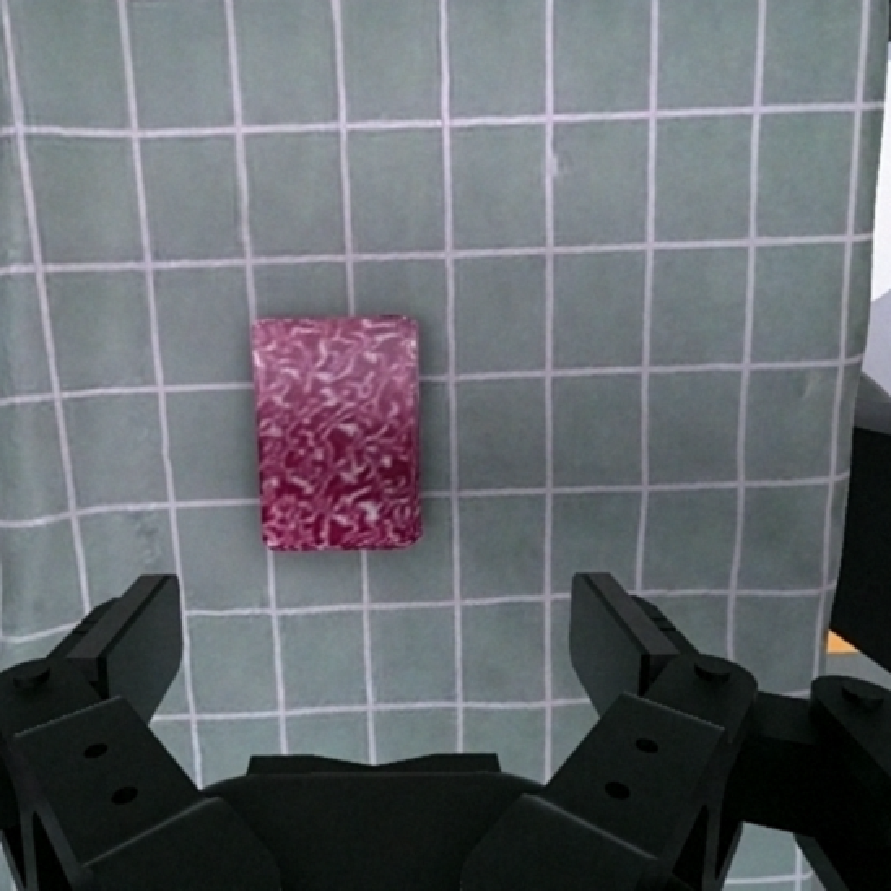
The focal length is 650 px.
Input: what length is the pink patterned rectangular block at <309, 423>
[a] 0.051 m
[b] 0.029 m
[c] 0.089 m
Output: c
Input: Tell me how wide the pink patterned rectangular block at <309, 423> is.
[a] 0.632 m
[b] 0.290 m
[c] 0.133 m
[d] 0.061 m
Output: d
